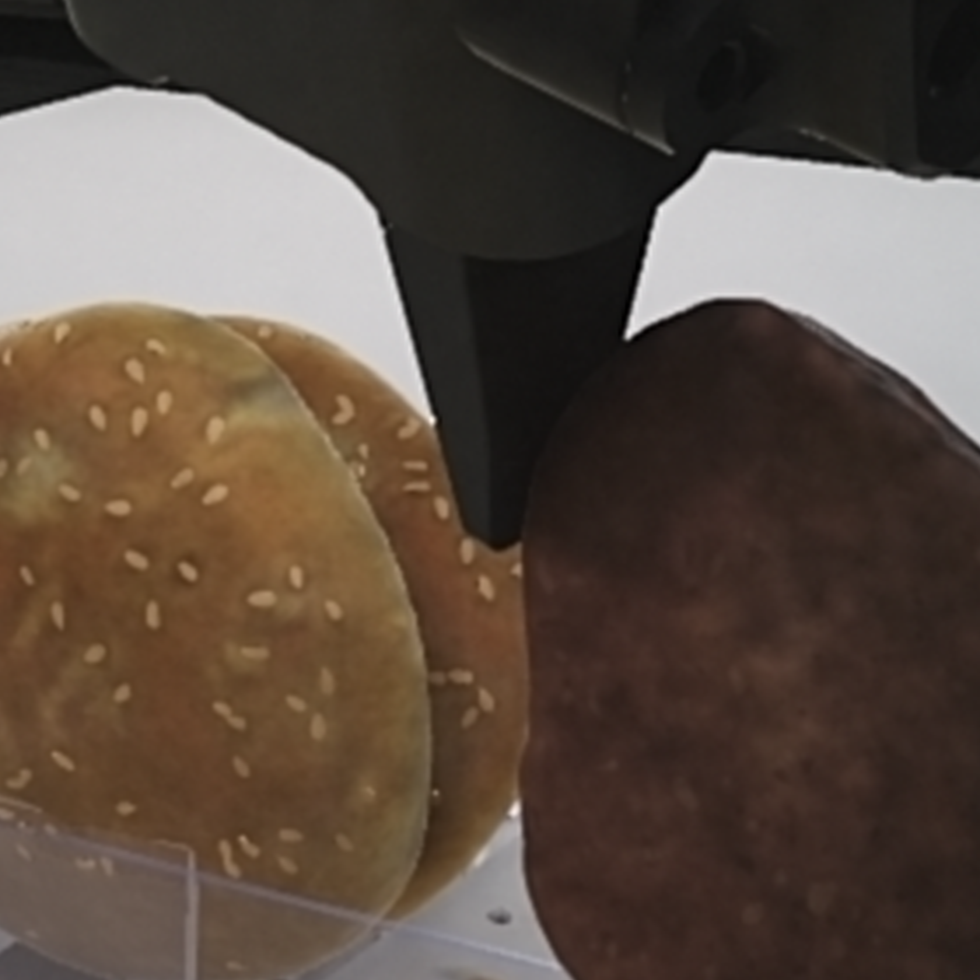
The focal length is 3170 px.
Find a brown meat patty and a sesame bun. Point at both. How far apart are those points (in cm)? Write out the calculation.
Brown meat patty: at (831, 533), depth ≈ 28.0 cm
Sesame bun: at (148, 666), depth ≈ 36.5 cm
Offset in the image plane ≈ 6.4 cm
Depth offset = 36.5 − 28.0 = 8.5 cm
Distance = √(offset in the image plane² + depth offset²) = √(6.4² + 8.5²) = 10.6 cm
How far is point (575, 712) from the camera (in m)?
0.296
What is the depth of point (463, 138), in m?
0.180
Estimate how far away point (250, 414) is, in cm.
36.7
